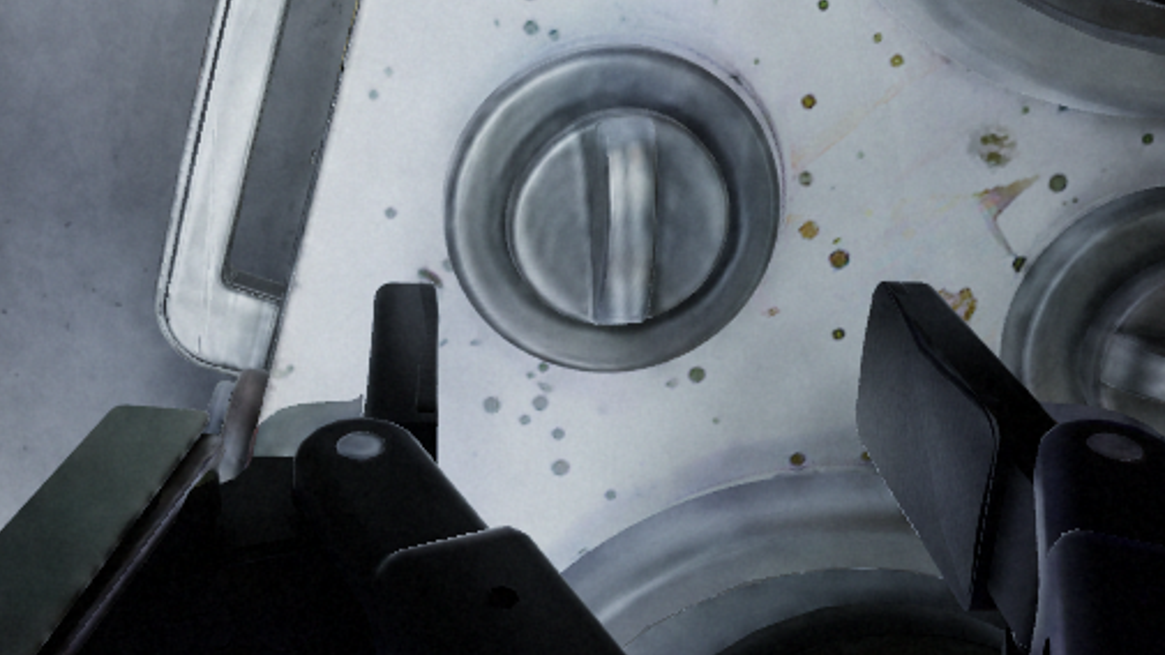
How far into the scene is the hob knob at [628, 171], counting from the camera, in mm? Approximately 189 millimetres.
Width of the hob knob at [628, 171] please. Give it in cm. Around 3.4 centimetres across.
